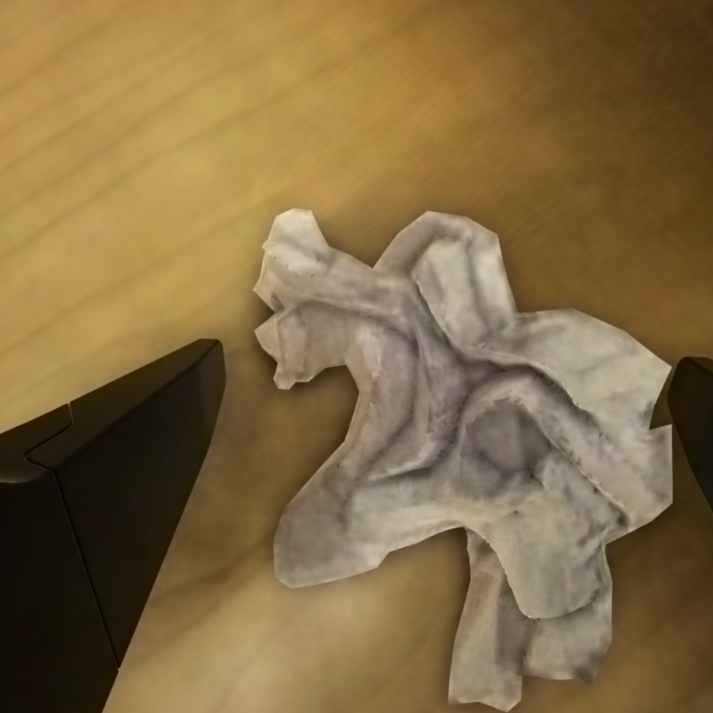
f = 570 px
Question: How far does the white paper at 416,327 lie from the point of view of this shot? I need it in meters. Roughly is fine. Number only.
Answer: 0.11

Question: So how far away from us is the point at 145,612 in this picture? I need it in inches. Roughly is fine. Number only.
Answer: 5

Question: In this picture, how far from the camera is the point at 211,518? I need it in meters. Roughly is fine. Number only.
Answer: 0.14

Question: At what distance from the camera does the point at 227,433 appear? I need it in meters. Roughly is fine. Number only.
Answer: 0.14

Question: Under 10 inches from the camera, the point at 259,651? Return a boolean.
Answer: true

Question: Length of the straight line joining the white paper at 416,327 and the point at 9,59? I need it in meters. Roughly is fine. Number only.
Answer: 0.15

